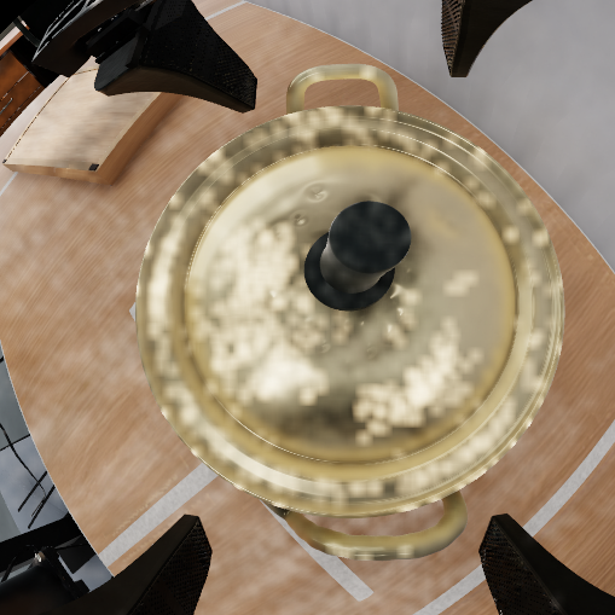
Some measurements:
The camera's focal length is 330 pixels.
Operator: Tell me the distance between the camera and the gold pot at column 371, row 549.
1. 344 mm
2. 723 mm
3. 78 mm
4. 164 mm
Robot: 3.
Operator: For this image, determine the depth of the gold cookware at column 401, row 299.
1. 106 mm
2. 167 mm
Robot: 1.
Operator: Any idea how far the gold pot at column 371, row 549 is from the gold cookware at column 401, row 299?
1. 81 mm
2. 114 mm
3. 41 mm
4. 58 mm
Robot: 1.
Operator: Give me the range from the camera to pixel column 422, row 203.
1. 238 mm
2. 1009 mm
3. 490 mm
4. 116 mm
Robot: 4.
